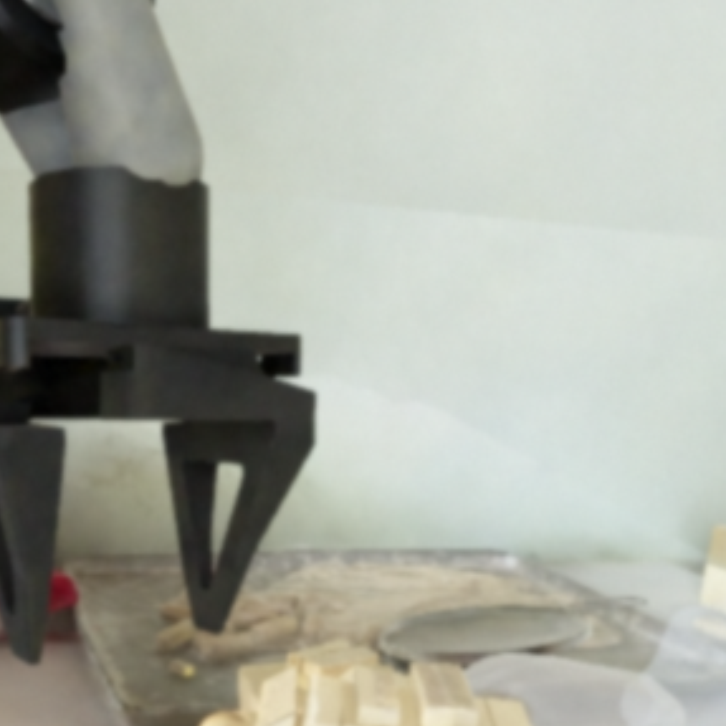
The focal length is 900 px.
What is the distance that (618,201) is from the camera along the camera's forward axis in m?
1.290

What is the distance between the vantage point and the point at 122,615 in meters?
0.876

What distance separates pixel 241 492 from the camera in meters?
0.292

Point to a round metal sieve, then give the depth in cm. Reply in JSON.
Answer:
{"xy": [486, 626], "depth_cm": 93.7}

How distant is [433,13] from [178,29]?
0.309 m

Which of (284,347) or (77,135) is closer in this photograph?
(77,135)

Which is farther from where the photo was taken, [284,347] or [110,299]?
[284,347]

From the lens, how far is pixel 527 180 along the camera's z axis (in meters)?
1.228

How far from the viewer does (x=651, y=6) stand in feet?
4.199

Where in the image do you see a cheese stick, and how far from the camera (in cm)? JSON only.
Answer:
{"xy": [368, 679], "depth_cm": 38.3}

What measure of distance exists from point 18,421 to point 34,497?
0.026 meters

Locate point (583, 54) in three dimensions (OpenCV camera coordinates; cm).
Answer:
(25.6, -36.9, 124.4)

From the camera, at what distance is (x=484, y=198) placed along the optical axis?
120.4 centimetres

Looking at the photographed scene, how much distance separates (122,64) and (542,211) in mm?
1037

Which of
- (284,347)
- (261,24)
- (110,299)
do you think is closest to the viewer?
(110,299)

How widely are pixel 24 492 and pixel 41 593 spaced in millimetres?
35

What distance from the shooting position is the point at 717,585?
1.148 m

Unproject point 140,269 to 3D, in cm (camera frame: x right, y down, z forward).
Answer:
(-6.5, -2.7, 26.0)

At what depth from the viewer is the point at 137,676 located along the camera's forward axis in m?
0.733
